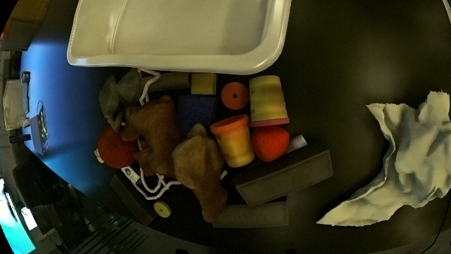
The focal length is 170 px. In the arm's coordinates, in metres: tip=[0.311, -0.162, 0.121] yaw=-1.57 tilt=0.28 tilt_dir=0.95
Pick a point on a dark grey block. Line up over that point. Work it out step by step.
Dark grey block: at (293, 169)
Spot straight below the gripper: (257, 177)
Error right in the picture ≈ 0.044 m
Error up in the picture ≈ 0.012 m
Picture right, in the arm's axes = (cos(yaw), sin(yaw)) = (cos(-1.57), sin(-1.57)) = (0.001, -1.000)
Picture up, in the arm's axes = (-sin(yaw), cos(yaw)) = (1.000, 0.001)
Move = error right × picture right + error up × picture up = 0.044 × (0.001, -1.000) + 0.012 × (1.000, 0.001) = (0.012, -0.044) m
Target = tip + move = (0.311, -0.162) + (0.012, -0.044) = (0.323, -0.206) m
Length of the move = √(0.012² + (-0.044)²) = 0.046 m
Lined up already (within 0.02 m)? 0.046 ≥ 0.02, so no
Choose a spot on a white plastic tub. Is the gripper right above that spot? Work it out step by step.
White plastic tub: at (177, 4)
Spot straight below the gripper: (257, 177)
Error right in the picture ≈ -0.138 m
Error up in the picture ≈ 0.263 m
Picture right, in the arm's axes = (cos(yaw), sin(yaw)) = (cos(-1.57), sin(-1.57)) = (0.001, -1.000)
Picture up, in the arm's axes = (-sin(yaw), cos(yaw)) = (1.000, 0.001)
Move = error right × picture right + error up × picture up = -0.138 × (0.001, -1.000) + 0.263 × (1.000, 0.001) = (0.263, 0.138) m
Target = tip + move = (0.311, -0.162) + (0.263, 0.138) = (0.574, -0.024) m
Length of the move = √(0.263² + 0.138²) = 0.297 m
Lined up (within 0.02 m)? 0.297 ≥ 0.02, so no
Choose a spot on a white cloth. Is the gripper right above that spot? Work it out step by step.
White cloth: at (418, 132)
Spot straight below the gripper: (257, 177)
Error right in the picture ≈ 0.224 m
Error up in the picture ≈ 0.066 m
Picture right, in the arm's axes = (cos(yaw), sin(yaw)) = (cos(-1.57), sin(-1.57)) = (0.001, -1.000)
Picture up, in the arm's axes = (-sin(yaw), cos(yaw)) = (1.000, 0.001)
Move = error right × picture right + error up × picture up = 0.224 × (0.001, -1.000) + 0.066 × (1.000, 0.001) = (0.066, -0.224) m
Target = tip + move = (0.311, -0.162) + (0.066, -0.224) = (0.377, -0.386) m
Length of the move = √(0.066² + (-0.224)²) = 0.234 m
Lined up (within 0.02 m)? 0.234 ≥ 0.02, so no
